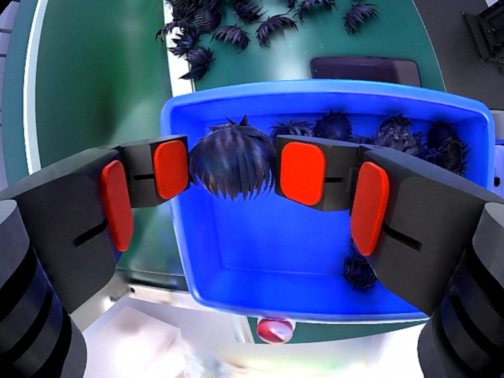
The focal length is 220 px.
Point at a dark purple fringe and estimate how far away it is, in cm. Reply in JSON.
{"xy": [277, 20], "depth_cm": 23.0}
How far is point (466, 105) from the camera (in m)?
0.154
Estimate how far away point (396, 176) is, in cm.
6.0
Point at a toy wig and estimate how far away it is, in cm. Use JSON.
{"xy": [245, 148], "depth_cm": 12.6}
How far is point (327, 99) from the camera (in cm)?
21.3
